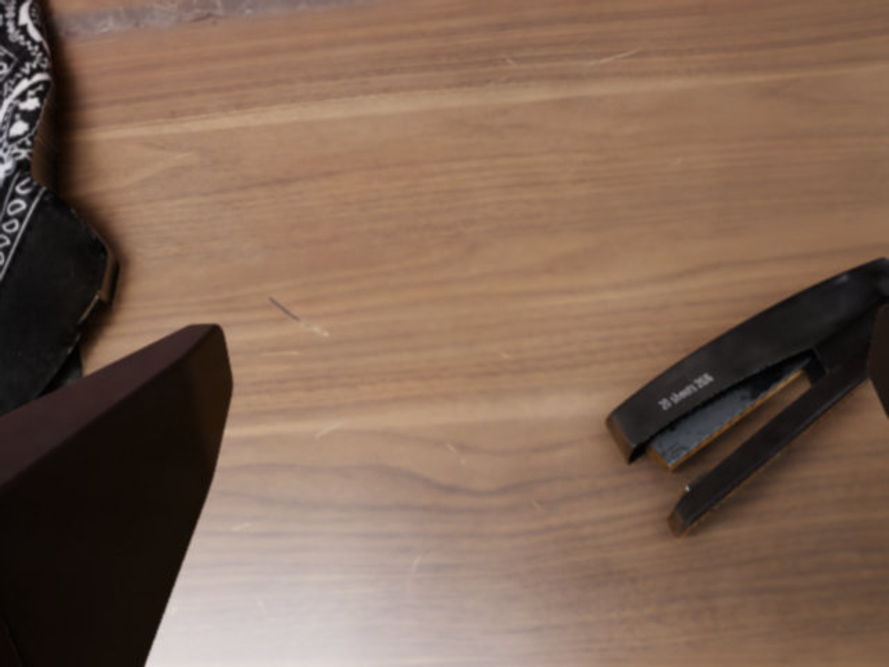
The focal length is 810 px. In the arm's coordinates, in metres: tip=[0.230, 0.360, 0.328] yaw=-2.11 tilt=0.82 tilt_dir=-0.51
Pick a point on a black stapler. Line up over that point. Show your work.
Black stapler: at (823, 325)
Where the gripper would land: (523, 530)
Offset right in the image ≈ 0.134 m
Offset up in the image ≈ 0.080 m
Image right, in the arm's axes = (cos(yaw), sin(yaw)) = (cos(-2.11), sin(-2.11)) = (-0.513, -0.858)
Image up, in the arm's axes = (-sin(yaw), cos(yaw)) = (0.858, -0.513)
Move = offset right × image right + offset up × image up = 0.134 × (-0.513, -0.858) + 0.080 × (0.858, -0.513) = (0.000, -0.156) m
Target = tip + move = (0.230, 0.360) + (0.000, -0.156) = (0.230, 0.204) m
Distance to move = √(0.000² + (-0.156)²) = 0.156 m
Lined up to begin with (within 0.02 m)? 0.156 ≥ 0.02, so no
